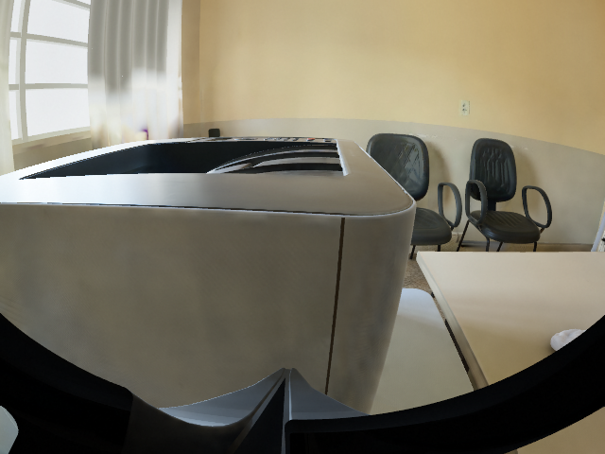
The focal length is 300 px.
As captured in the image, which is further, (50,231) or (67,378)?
(50,231)

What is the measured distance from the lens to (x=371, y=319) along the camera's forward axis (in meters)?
0.108

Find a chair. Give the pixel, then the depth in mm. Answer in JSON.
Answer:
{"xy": [514, 232], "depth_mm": 1557}

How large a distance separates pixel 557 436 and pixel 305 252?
36.9 centimetres

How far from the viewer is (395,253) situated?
10.2cm

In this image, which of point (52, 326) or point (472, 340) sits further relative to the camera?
point (472, 340)

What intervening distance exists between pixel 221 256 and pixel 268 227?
0.020m

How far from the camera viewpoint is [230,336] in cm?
11.3

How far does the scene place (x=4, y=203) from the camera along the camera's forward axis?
0.105 metres

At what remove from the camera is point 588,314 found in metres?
0.370

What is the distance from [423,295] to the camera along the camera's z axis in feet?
1.698

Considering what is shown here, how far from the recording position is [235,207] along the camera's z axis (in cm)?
9.7

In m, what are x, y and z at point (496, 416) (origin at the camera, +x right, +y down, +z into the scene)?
(0.017, 0.017, 0.019)

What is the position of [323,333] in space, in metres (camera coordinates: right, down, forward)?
(0.008, 0.040, 0.108)

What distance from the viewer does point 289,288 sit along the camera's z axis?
4.04 inches

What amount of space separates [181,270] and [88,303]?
64 millimetres

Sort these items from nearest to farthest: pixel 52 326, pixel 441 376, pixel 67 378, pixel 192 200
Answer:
pixel 67 378
pixel 192 200
pixel 52 326
pixel 441 376

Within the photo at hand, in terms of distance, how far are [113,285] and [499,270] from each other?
0.680 meters
